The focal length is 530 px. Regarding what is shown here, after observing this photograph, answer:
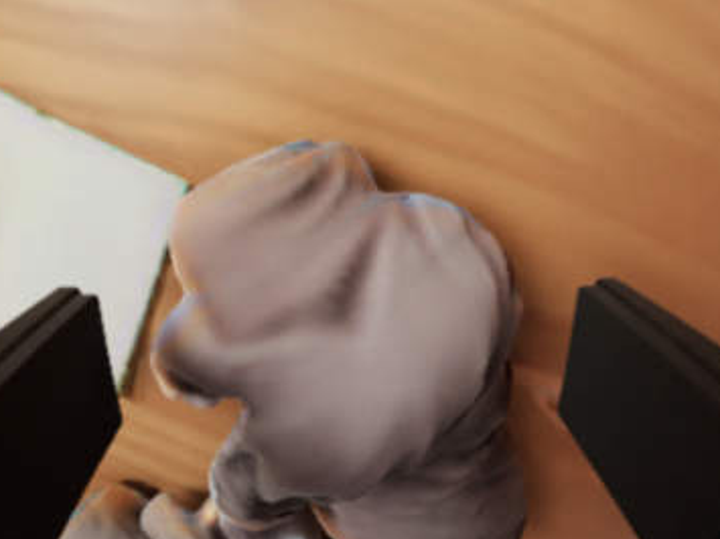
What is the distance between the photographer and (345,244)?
7.1 cm

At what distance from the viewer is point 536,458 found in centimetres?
12.2

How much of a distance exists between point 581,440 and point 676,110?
0.058m

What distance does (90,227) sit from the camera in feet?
0.336

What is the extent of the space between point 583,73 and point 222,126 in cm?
6.4

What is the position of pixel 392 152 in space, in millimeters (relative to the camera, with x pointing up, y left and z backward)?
(20, -6, -90)

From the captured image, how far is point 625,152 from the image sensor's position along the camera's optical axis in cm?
8.5

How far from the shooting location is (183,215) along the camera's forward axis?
0.076m

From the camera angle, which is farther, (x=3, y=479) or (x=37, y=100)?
(x=37, y=100)

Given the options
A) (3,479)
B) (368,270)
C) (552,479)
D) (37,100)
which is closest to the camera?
(3,479)

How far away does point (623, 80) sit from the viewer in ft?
0.258

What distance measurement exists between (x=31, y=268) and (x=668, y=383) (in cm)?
12.6

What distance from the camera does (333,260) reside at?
7.0 centimetres

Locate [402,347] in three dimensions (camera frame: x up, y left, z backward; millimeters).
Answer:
(-10, -5, -68)

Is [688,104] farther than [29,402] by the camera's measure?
Yes

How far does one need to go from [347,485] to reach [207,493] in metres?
0.093

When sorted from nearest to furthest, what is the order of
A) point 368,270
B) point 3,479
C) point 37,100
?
point 3,479
point 368,270
point 37,100

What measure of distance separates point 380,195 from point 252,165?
1.9 cm

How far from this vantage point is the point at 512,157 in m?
0.088

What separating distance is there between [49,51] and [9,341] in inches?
2.61

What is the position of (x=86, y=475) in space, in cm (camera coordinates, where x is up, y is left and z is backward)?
(-2.8, 3.7, -6.1)

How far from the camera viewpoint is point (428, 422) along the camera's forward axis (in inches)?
2.71

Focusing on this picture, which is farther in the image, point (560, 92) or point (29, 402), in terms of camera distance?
point (560, 92)
